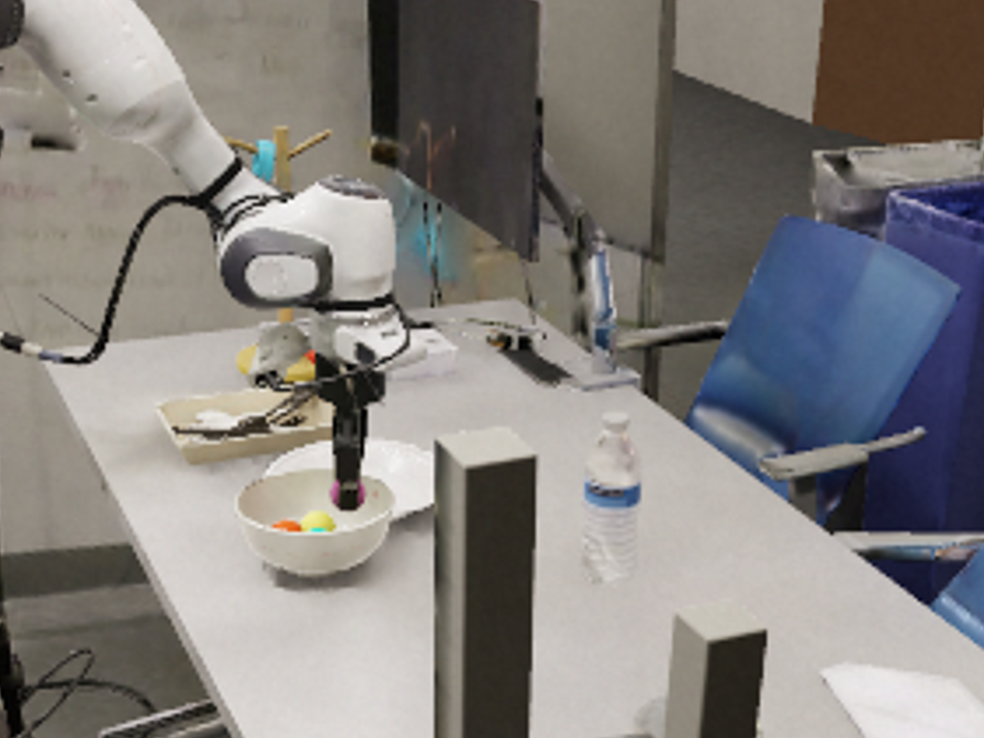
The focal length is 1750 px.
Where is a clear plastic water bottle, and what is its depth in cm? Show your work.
Position in the image: (621, 512)
Edges: (611, 430), (611, 587)
Apparent size = 587 - 430 = 157 px
Real size ≈ 17.7 cm
Depth = focal length · real size / apparent size = 1750 · 17.7 / 157 = 197.3 cm
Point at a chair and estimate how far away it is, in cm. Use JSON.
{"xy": [782, 372], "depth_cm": 275.2}
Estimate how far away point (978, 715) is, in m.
1.68
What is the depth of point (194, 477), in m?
2.14
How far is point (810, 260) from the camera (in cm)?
277.5
